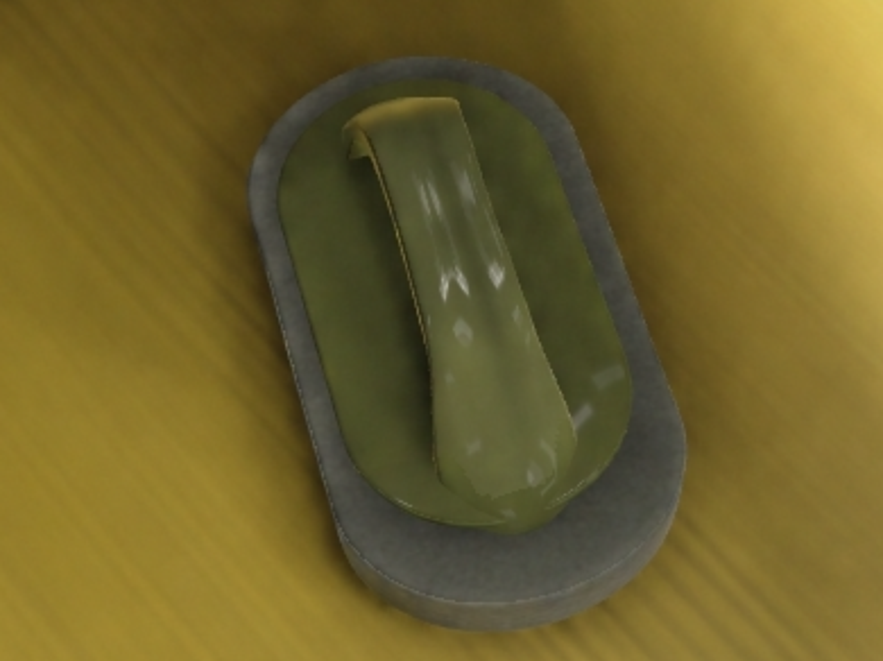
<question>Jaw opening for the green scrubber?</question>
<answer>78 mm</answer>
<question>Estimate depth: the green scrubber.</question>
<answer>345 mm</answer>
